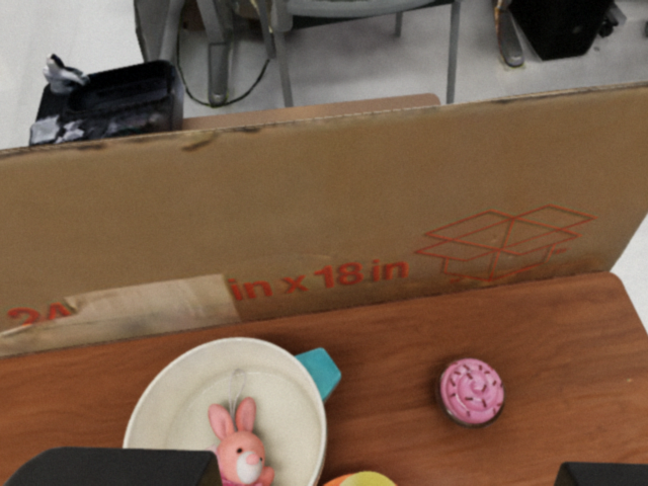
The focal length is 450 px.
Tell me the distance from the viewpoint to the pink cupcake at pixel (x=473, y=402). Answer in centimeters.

30.6 centimeters.

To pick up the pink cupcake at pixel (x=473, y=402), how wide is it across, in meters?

0.051 meters.

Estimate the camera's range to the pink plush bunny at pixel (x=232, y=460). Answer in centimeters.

29.7 centimeters.

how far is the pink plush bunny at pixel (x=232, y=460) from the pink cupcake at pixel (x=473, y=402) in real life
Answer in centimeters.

16.5 centimeters.

